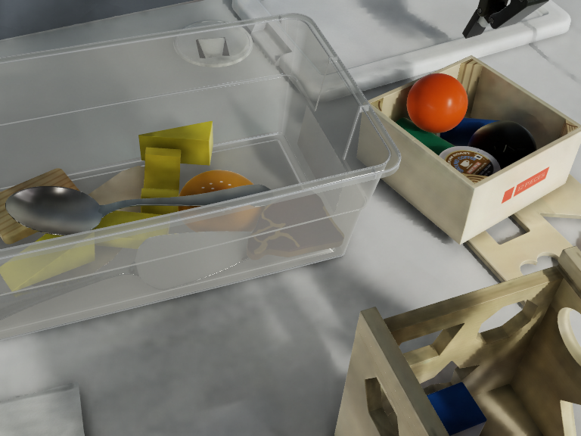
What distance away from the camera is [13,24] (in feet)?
2.557

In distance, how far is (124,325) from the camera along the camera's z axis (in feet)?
1.838

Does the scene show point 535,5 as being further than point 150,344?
Yes

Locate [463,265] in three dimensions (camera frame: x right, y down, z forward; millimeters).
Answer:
(139, 38, 617)

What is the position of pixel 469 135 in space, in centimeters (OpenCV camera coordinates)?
(15.9, -7.4, 68.4)

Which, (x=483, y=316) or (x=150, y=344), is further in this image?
(x=150, y=344)

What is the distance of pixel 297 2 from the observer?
848mm

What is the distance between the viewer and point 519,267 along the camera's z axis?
2.005 ft

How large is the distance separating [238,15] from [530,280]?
1.668 ft

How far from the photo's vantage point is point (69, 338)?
55.0 centimetres

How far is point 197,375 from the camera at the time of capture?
0.536 meters

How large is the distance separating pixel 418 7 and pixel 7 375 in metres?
0.580

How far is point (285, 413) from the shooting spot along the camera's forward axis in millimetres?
519

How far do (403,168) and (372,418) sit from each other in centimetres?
26.6

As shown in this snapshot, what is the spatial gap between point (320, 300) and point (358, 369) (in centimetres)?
15.7

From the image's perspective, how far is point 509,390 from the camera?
534mm

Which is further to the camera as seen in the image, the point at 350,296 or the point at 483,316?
the point at 350,296
